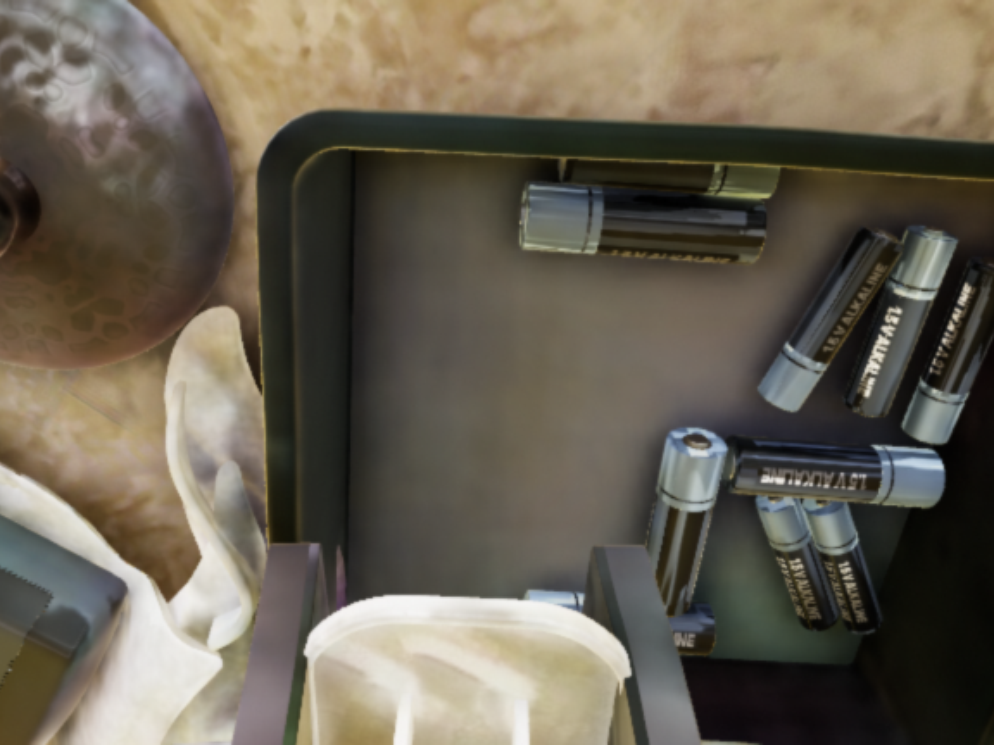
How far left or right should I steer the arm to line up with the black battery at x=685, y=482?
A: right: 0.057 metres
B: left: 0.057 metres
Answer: A: right: 0.057 metres
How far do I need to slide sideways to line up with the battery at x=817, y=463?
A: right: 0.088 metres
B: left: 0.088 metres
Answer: A: right: 0.088 metres
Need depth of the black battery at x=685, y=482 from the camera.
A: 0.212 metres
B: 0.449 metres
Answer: A: 0.212 metres
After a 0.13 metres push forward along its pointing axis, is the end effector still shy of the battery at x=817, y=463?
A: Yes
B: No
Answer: B: No
